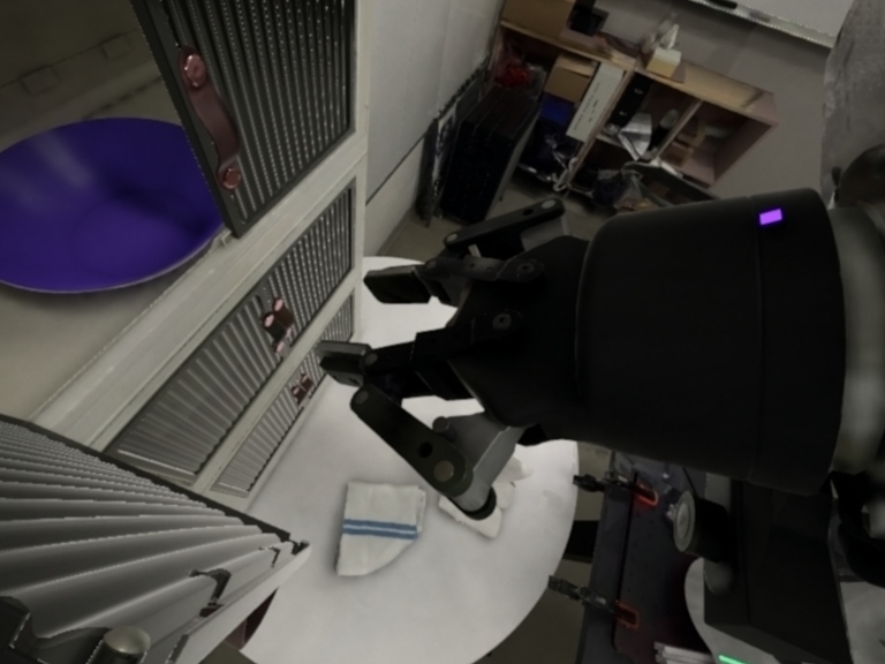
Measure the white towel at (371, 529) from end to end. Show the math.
Real size ≈ 14.8 cm
Endpoints: (343, 525), (418, 536)
Size in the image = √((418 - 343)² + (536 - 525)²) = 76 px
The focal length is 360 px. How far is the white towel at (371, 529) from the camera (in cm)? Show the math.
Distance from the camera = focal length × real size / size in the image = 360 × 14.8 / 76 = 70.1 cm
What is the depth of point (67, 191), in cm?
34.1
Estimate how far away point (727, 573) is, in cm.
11.8
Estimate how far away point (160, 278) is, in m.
0.33
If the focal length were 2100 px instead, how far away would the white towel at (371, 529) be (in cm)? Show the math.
Distance from the camera = focal length × real size / size in the image = 2100 × 14.8 / 76 = 408.9 cm
